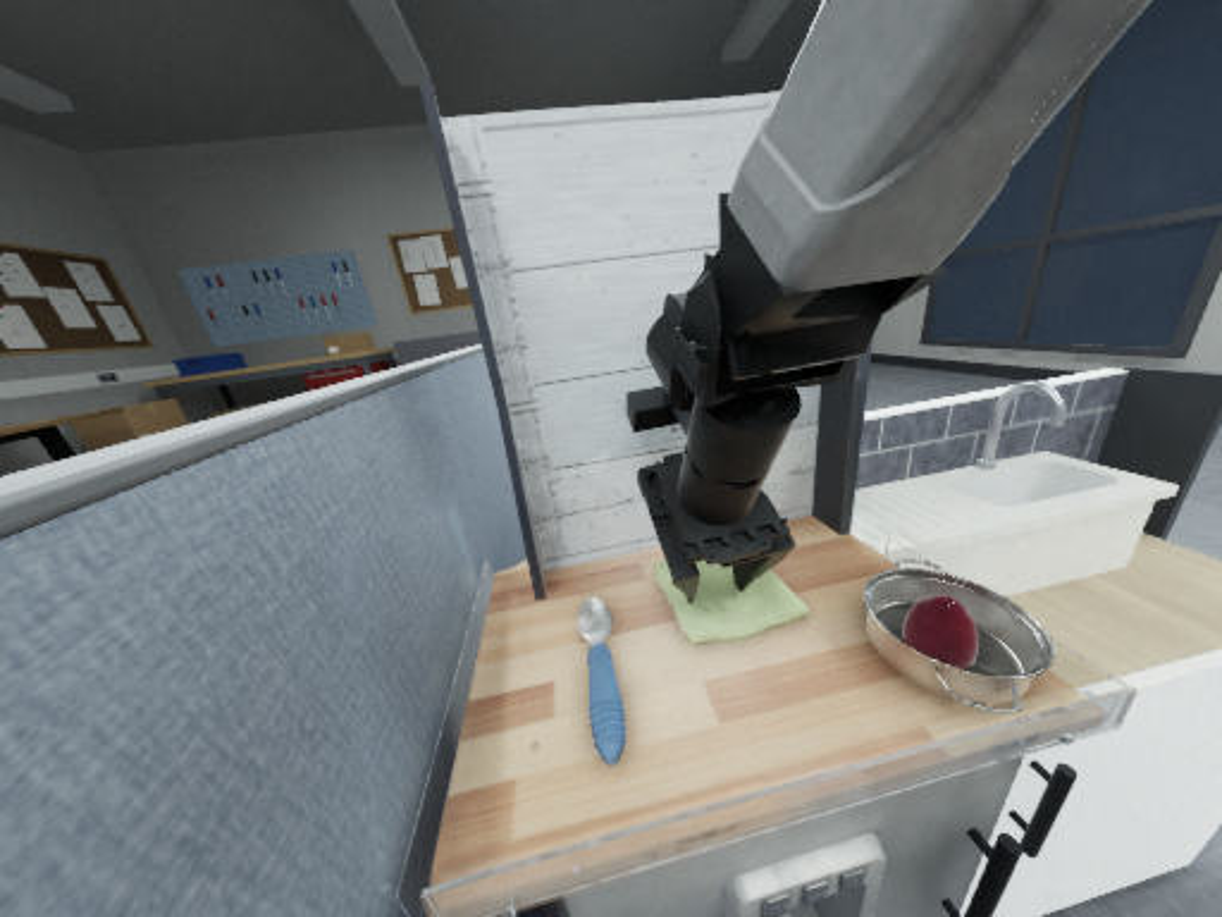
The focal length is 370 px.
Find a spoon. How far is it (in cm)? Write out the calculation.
Pixel: (600, 655)
Edges: (591, 597), (612, 765)
Size in the image = sqrt((612 - 591)^2 + (765 - 597)^2) = 169 px
True size: about 13.8 cm
Depth = focal length * true size / size in the image = 370 * 13.8 / 169 = 30.2 cm
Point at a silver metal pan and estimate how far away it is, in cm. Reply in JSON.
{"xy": [986, 681], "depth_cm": 22.4}
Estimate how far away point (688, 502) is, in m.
0.27
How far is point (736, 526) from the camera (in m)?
0.27
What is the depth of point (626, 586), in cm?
37.9
